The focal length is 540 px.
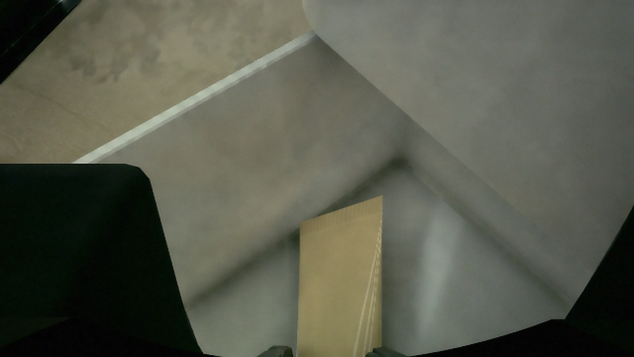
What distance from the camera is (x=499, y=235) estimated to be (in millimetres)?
165

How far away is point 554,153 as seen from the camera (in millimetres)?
79

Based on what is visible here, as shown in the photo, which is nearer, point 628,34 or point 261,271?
point 628,34

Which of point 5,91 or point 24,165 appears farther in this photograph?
point 5,91

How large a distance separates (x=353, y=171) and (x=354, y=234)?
0.04 meters

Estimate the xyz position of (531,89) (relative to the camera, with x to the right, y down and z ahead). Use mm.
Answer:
(30, -13, 76)

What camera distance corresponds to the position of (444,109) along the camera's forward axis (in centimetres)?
9.5

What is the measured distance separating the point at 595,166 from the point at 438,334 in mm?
90

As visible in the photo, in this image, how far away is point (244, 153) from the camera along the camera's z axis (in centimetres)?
13.1

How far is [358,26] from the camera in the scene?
0.10 metres

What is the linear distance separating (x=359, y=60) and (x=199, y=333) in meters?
0.09

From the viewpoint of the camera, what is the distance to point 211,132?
0.12 m

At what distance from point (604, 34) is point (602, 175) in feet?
0.07

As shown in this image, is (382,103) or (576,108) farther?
(382,103)

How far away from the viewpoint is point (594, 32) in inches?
2.50

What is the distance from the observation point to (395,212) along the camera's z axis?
175 mm

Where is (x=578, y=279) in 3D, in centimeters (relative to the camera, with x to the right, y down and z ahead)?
(7.1, 2.8, 14.7)
